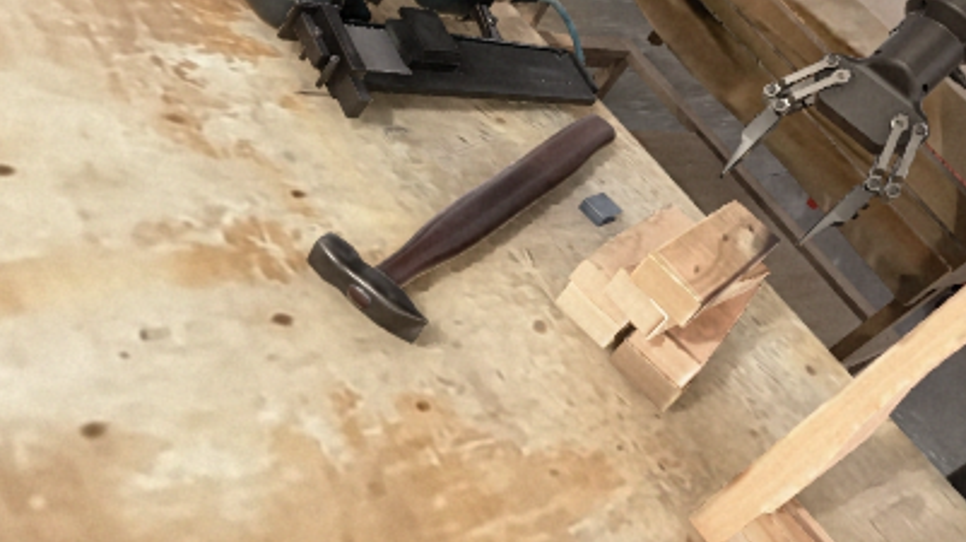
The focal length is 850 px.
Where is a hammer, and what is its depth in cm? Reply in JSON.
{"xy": [588, 131], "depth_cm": 78.9}
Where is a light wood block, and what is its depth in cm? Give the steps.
Position in the image: (678, 263)
Edge pixels: (681, 232), (729, 288)
Span in pixels = √((729 - 681)² + (288 - 232)²) = 74 px
Real span ≈ 4.9 cm
Depth = focal length · real span / span in pixels = 850 · 4.9 / 74 = 56.3 cm
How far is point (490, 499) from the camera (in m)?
0.454
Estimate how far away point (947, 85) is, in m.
1.351
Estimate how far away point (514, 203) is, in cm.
64.1
